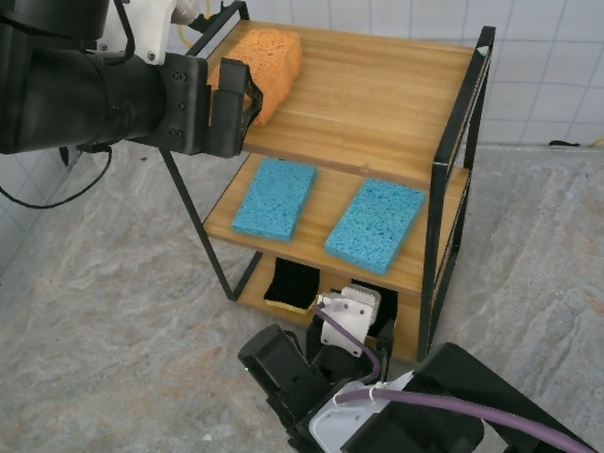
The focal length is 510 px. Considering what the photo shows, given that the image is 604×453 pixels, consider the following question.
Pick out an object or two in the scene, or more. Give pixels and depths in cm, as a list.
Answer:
- blue cleaning sponge [286,190]: 64.8 cm

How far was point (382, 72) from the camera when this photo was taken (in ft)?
1.707

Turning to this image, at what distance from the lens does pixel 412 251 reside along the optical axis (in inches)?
23.02

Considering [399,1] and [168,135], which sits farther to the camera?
[399,1]

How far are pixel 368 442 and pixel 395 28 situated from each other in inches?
27.33

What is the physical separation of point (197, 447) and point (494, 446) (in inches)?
14.28

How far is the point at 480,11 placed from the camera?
0.767 metres

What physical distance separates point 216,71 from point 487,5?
474mm

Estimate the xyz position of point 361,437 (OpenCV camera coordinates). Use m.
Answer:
(0.033, 0.115, 0.282)

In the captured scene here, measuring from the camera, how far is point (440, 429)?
30.9cm

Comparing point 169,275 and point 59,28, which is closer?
point 59,28

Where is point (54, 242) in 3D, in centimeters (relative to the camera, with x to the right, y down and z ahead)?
(-43.2, 2.8, 90.0)

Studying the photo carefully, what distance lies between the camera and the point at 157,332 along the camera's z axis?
0.762 m

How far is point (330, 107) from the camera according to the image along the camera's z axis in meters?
0.494

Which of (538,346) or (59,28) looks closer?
(59,28)

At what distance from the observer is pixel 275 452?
635 mm

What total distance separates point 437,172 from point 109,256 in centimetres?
63.7

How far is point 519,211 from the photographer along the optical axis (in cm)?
82.1
